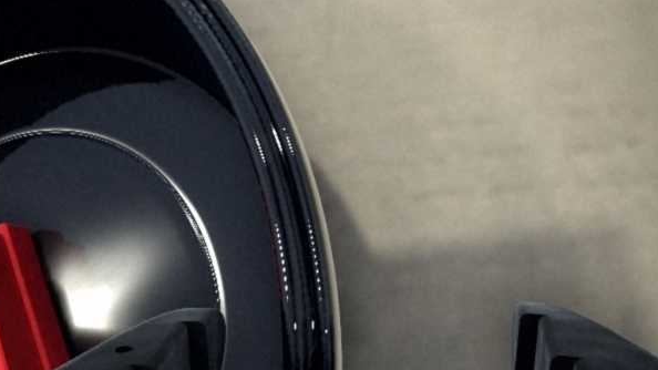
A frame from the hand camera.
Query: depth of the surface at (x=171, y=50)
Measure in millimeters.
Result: 100mm
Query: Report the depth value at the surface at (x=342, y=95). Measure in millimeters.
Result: 106mm
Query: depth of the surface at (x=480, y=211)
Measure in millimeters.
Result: 96mm
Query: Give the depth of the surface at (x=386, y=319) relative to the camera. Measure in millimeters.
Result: 97mm
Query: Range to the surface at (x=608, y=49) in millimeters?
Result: 96mm
